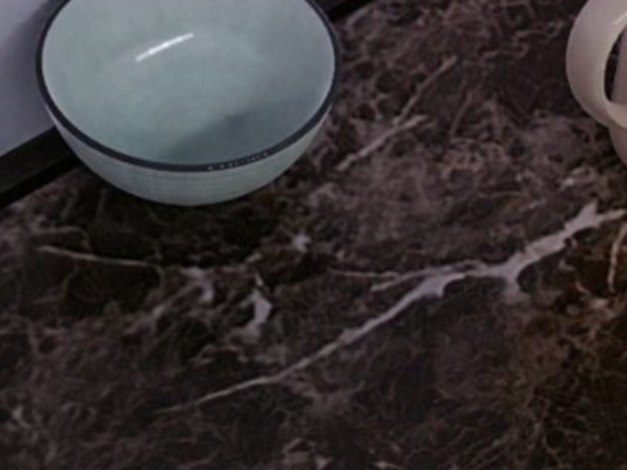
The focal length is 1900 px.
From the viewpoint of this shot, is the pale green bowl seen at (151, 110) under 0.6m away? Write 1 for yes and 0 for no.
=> 0
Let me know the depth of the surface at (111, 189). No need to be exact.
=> 0.75m.
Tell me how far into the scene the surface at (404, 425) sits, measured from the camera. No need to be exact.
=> 0.68m.
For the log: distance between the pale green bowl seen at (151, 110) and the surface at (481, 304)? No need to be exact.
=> 0.15m.
